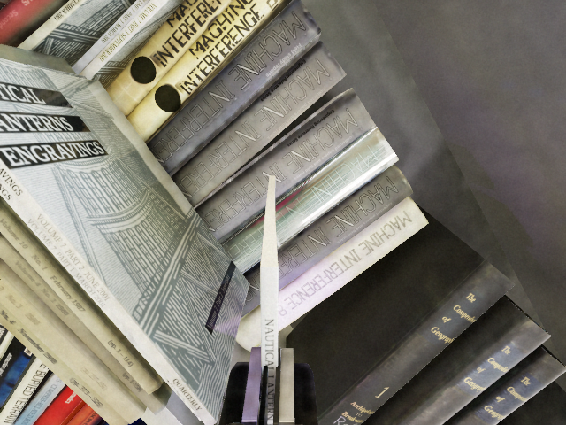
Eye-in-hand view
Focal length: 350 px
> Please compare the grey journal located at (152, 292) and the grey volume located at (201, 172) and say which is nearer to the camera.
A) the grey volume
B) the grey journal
B)
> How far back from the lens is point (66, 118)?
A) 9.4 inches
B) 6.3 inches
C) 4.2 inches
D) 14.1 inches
A)
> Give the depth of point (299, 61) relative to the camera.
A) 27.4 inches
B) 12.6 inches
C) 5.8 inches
B)
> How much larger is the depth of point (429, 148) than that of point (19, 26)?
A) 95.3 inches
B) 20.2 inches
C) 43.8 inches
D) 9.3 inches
D)
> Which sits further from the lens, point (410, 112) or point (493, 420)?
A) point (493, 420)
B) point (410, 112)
B)
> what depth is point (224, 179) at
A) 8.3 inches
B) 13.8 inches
B)
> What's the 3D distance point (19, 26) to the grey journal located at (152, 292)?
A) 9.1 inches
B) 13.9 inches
A)
